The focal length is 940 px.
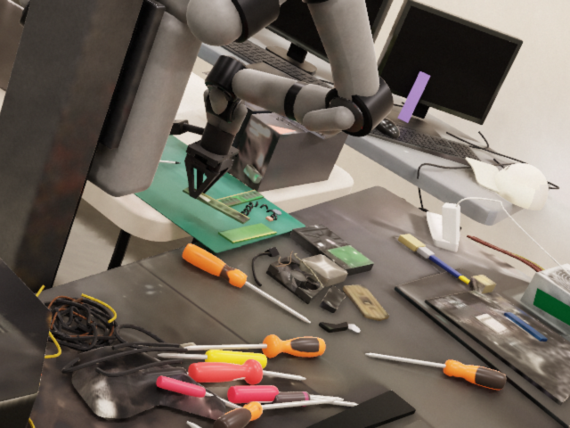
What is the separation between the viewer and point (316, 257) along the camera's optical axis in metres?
1.795

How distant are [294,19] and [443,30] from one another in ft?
1.532

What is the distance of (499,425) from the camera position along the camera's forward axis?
5.056ft

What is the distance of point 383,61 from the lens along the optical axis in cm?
284.0

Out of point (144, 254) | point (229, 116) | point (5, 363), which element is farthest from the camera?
point (144, 254)

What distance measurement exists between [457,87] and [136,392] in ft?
6.333

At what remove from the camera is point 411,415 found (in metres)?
1.466

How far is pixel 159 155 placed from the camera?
1.406m

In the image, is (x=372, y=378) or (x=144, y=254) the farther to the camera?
(x=144, y=254)

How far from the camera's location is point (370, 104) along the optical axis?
4.562 feet

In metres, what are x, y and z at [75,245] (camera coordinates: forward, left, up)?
(3.015, 0.677, -0.102)

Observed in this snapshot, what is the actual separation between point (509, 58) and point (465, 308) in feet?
4.170

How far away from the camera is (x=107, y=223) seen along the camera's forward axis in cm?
322.8

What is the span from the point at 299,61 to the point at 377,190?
2.768 feet

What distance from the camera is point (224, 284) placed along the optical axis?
5.266 ft

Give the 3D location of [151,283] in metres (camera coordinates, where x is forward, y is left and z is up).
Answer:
(1.516, 0.216, -0.113)

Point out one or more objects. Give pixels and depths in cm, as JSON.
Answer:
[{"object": "red screwdriver", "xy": [209, 375], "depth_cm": 131.1}, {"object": "monitor", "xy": [429, 52], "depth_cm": 284.5}, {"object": "blue handled brush", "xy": [403, 239], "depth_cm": 206.6}, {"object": "green ram stick", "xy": [216, 207], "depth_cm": 174.2}]

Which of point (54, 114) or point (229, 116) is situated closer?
point (54, 114)
